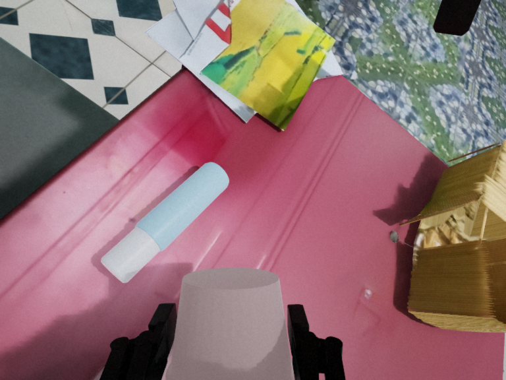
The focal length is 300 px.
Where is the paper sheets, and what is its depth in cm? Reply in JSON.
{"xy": [258, 61], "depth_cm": 31.9}
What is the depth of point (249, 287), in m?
0.137
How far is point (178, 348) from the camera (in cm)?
14.0
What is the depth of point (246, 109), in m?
0.293
